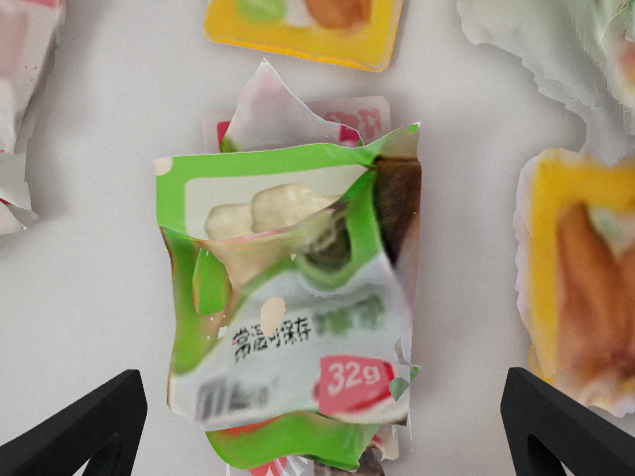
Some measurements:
If the gripper were to line up with pixel (x=514, y=49), would it shift left or right?
(a) right
(b) left
a
If the gripper were to line up with pixel (x=604, y=249), would it shift left or right?
(a) right
(b) left
a
Going 40 mm along the direction the fingers point: short of pixel (x=604, y=249) still?
(a) No
(b) Yes
b
End effector frame, image vertical: up or down toward pixel (x=514, y=49)?
(a) up
(b) down
a
How far left or right of the fingertips is pixel (x=312, y=445) (mm)?
Left 3 mm
Question for the scene: gripper goes 50 mm ahead in its facing direction — is pixel (x=312, y=445) still beyond it?
(a) Yes
(b) No
b
